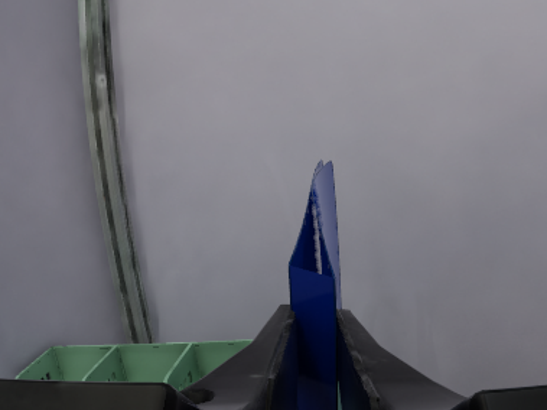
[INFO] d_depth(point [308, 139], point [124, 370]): 90 mm
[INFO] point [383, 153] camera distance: 511 mm
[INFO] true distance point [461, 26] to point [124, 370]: 499 mm
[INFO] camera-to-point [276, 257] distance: 559 mm
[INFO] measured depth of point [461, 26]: 467 mm
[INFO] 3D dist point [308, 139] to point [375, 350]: 440 mm
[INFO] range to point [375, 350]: 100 mm
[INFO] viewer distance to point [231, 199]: 559 mm
